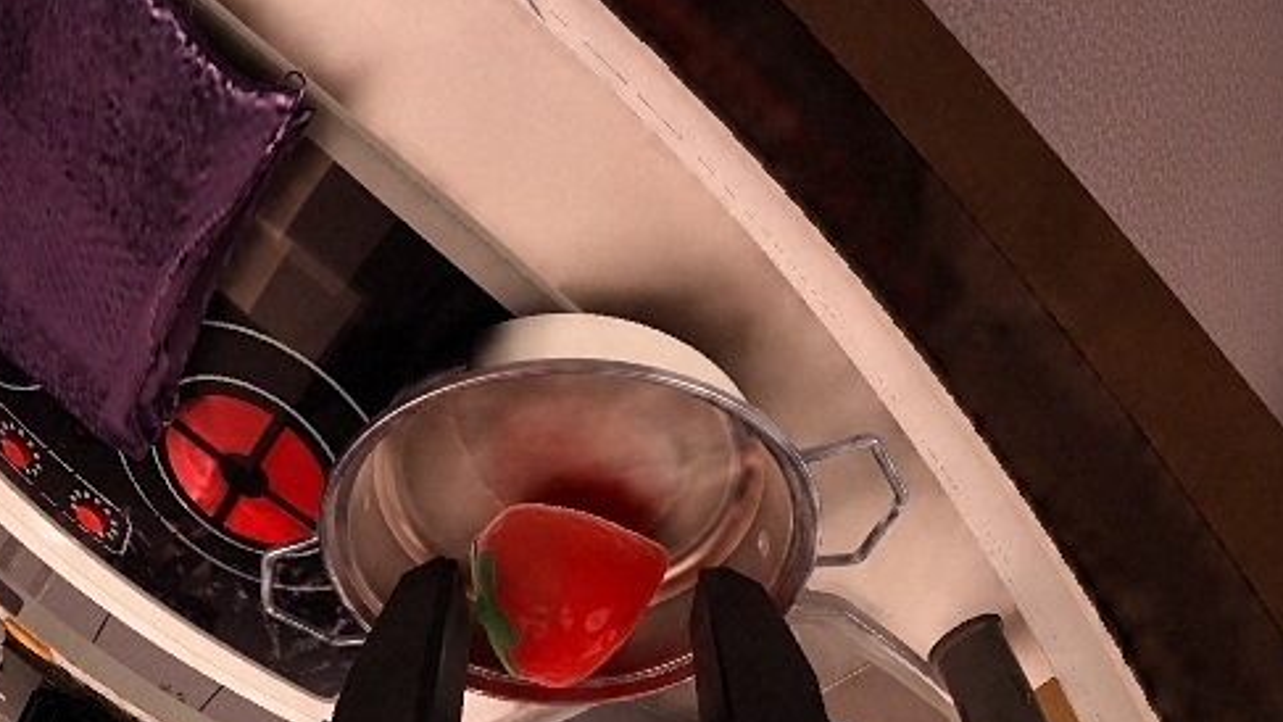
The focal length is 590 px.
need width of the red toy located at 573,578
Answer: 1.5 inches
How far does the purple folded towel located at 140,154 lie from the point of view of this shot?
Answer: 3.2 inches
How far does the red toy located at 573,578 sit from the purple folded towel located at 140,154?
Answer: 4.6 inches
